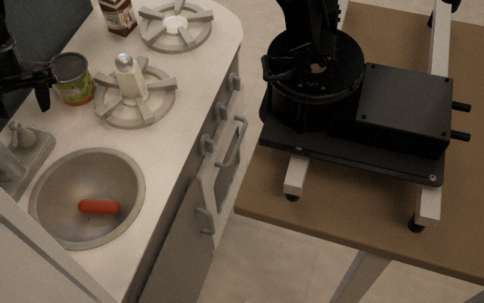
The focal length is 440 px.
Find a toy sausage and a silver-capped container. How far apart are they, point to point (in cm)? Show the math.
Toy sausage: pixel (103, 207), depth ≈ 64.3 cm
Silver-capped container: pixel (125, 73), depth ≈ 64.9 cm
Gap across the image ≈ 20.2 cm
Depth gap = 64.9 - 64.3 = 0.6 cm
Straight-line distance = sqrt(gap across the image^2 + depth gap^2) = sqrt(20.2^2 + 0.6^2) = 20.2 cm
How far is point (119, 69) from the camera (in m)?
0.645
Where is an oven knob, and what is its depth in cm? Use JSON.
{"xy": [208, 148], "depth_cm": 72.2}
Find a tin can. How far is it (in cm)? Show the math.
Position in the image: (79, 76)
Edges: (62, 53), (82, 105)
Span in the image = sqrt((82 - 62)^2 + (105 - 53)^2) = 56 px
True span ≈ 8.6 cm
Distance from the camera = focal length * true span / span in the image = 440 * 8.6 / 56 = 67.6 cm
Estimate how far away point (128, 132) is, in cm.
67.4
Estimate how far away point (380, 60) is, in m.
0.625
